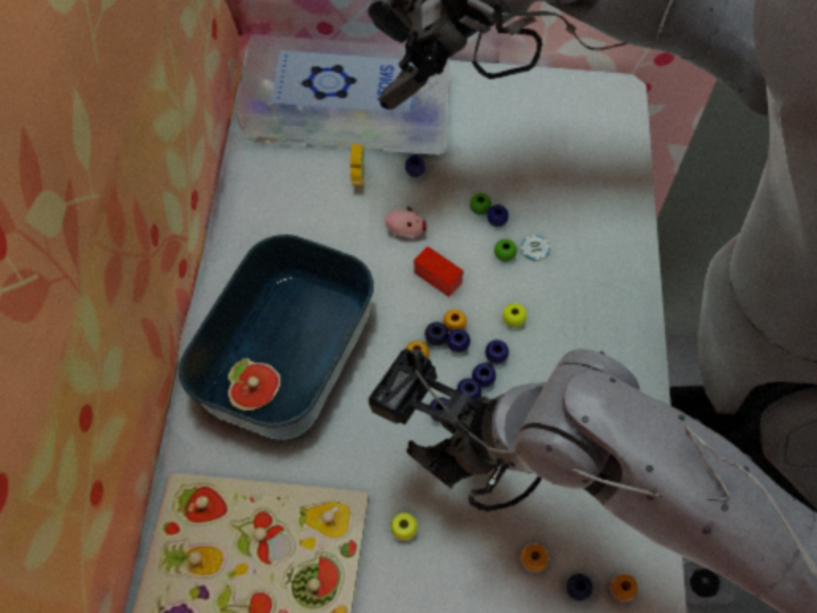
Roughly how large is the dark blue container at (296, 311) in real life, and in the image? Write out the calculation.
True span ≈ 24.9 cm
Edge pixels: (230, 422), (323, 245)
Apparent span = √((323 - 230)² + (422 - 245)²) = 200 px
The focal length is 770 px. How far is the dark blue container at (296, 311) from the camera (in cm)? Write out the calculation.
Distance from the camera = focal length × true span / apparent span = 770 × 24.9 / 200 = 95.9 cm
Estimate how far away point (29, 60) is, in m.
0.569
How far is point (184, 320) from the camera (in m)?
0.966
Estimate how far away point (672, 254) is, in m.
1.989
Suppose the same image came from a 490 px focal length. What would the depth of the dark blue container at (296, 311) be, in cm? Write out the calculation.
Distance from the camera = focal length × true span / apparent span = 490 × 24.9 / 200 = 61.0 cm
